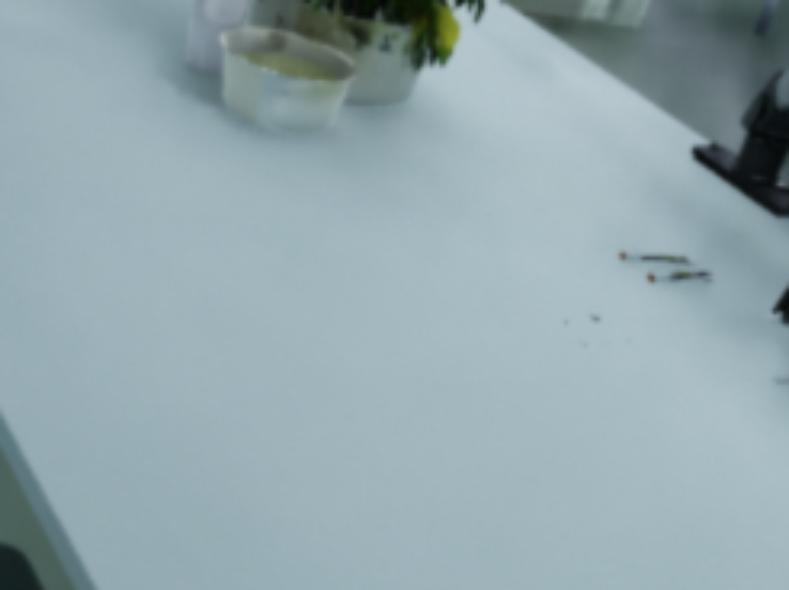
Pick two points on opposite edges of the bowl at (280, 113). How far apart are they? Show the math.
Physical span ≈ 14.2 cm
Edge pixels: (225, 62), (343, 101)
Span in the image = √((343 − 225)² + (101 − 62)²) = 124 px
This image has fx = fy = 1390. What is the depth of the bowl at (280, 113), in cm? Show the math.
Depth = focal length × physical span / span in the image = 1390 × 14.2 / 124 = 159.2 cm
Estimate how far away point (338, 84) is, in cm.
161.5
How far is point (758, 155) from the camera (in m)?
1.901
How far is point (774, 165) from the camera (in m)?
1.908
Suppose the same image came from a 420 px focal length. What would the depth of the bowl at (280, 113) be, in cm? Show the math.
Depth = focal length × physical span / span in the image = 420 × 14.2 / 124 = 48.1 cm
